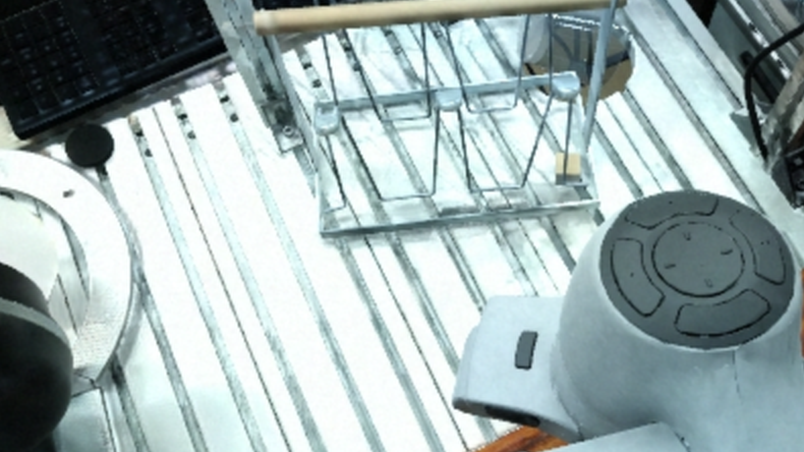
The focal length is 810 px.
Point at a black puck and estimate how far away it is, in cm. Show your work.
Location: (86, 153)
Edge pixels: (65, 146), (113, 146)
Size in the image = 113 − 65 = 48 px
Actual size ≈ 4.2 cm
Depth = focal length × actual size ÷ size in the image = 810 × 4.2 ÷ 48 = 70.9 cm
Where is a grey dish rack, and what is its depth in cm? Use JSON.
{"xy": [277, 21], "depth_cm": 50.5}
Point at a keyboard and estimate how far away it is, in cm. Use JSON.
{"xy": [37, 92], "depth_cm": 73.1}
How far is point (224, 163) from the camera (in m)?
0.703
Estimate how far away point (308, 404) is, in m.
0.624
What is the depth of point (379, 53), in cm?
74.0
